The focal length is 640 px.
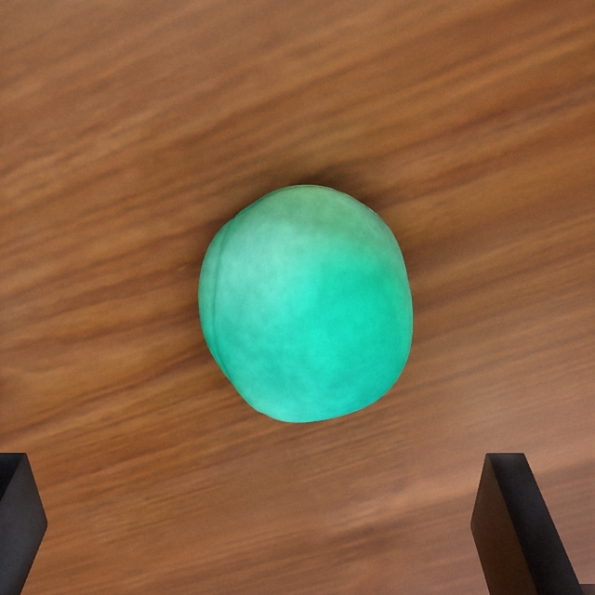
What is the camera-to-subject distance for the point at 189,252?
0.21m

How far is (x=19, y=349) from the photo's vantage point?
0.780ft

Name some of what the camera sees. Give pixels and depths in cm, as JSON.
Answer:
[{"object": "green ball", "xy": [315, 263], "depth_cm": 15.6}]

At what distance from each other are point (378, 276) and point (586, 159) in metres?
0.08

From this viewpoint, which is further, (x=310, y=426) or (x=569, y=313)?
(x=310, y=426)

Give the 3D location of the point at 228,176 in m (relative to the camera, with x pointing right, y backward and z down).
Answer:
(-0.022, -0.201, -0.038)

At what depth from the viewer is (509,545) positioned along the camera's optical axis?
106 millimetres

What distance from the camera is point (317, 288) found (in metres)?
0.15

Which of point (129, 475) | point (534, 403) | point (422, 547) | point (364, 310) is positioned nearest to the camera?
point (364, 310)

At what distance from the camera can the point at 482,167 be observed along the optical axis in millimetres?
198

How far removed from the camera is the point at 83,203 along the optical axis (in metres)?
0.21

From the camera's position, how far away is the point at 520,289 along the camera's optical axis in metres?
0.22

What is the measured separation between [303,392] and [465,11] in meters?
0.11

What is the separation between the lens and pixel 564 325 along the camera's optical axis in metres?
0.23

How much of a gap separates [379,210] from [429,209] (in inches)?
0.63

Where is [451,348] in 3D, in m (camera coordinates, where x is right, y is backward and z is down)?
(0.057, -0.235, 0.019)

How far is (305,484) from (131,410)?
81 millimetres

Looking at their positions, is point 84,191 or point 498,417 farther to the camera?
point 498,417
